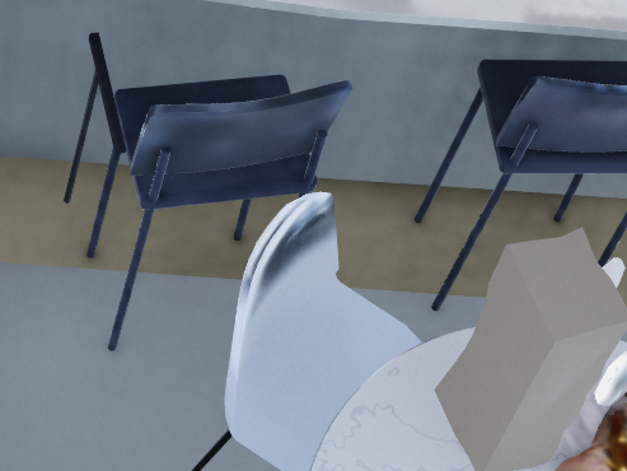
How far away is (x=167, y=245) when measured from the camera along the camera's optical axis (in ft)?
16.106

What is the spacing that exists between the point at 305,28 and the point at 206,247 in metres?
0.676

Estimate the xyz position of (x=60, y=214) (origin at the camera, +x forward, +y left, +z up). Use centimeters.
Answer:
(489.4, 64.5, 5.3)

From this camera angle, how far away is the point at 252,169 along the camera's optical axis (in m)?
4.266

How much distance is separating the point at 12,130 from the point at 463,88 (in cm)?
114.3

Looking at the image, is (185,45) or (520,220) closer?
(185,45)

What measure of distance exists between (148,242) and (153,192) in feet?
2.507

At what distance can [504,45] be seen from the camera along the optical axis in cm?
468.3

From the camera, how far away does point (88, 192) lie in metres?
4.947

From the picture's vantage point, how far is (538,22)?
433.7cm

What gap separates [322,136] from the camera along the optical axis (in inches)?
162.72

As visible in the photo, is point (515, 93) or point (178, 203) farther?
point (515, 93)

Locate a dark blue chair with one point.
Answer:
(523, 101)

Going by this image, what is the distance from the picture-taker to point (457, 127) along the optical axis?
16.284 ft

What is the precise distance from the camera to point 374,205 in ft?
16.754

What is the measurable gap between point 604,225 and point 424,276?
1.830 feet

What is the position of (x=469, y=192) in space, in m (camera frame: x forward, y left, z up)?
(5.193, -0.421, 0.115)

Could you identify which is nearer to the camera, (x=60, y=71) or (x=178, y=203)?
(x=178, y=203)
